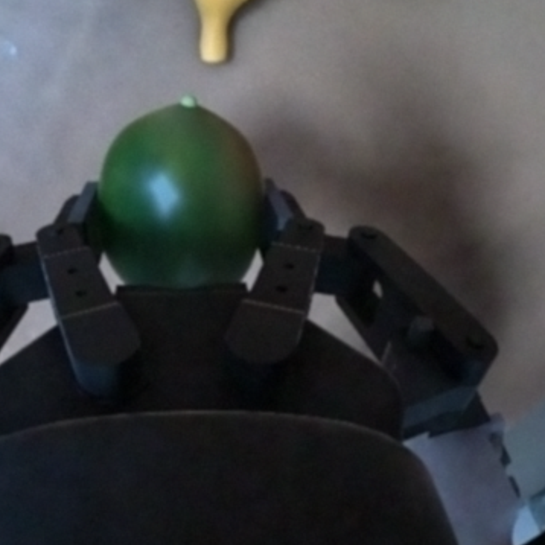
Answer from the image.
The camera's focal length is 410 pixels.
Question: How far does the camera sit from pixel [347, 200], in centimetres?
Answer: ~27.7 centimetres.

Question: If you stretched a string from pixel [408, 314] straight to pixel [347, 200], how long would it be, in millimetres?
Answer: ~191 millimetres.

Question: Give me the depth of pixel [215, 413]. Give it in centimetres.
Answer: ~3.7 centimetres.

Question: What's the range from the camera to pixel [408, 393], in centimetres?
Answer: ~8.1 centimetres.

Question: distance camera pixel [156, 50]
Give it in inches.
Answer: ~7.8 inches.

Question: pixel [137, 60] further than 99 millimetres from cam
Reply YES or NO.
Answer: YES.

